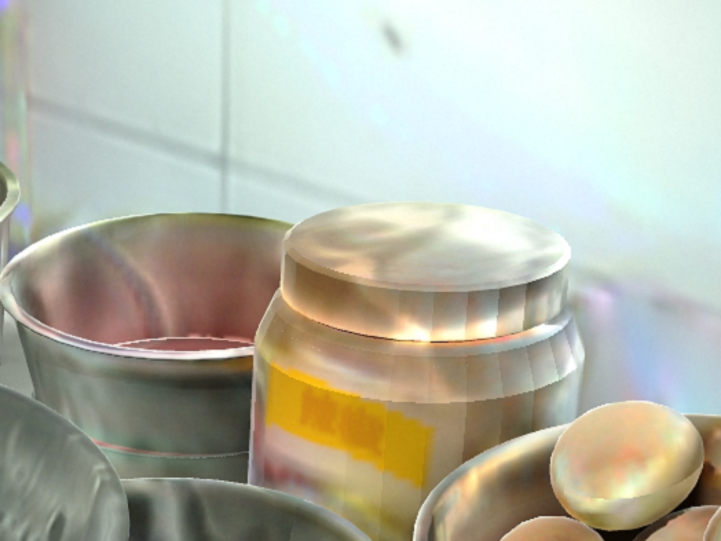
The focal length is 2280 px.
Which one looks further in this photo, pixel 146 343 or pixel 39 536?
pixel 146 343

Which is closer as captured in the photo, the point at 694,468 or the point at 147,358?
the point at 694,468

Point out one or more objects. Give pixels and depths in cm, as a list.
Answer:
- egg [597, 461]: 73.5 cm

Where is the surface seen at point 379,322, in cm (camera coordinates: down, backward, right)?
(1.7, -76.2, 0.6)

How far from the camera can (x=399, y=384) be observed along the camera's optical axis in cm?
75.9

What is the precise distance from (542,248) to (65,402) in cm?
21.1

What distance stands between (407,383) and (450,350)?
0.060 ft

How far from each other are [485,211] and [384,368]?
0.106 meters

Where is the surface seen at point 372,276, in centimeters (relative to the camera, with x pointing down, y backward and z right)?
(0.2, -76.5, 0.4)

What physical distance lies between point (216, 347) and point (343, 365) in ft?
0.751

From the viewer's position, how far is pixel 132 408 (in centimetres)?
87.4

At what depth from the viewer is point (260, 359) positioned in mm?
797

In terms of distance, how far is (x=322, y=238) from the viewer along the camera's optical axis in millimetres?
803

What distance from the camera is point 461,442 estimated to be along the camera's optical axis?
76.4cm

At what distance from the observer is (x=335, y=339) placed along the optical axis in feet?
2.526

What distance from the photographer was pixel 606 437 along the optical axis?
0.738 metres

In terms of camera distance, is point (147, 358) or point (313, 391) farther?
point (147, 358)

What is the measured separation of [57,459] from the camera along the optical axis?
24.77 inches
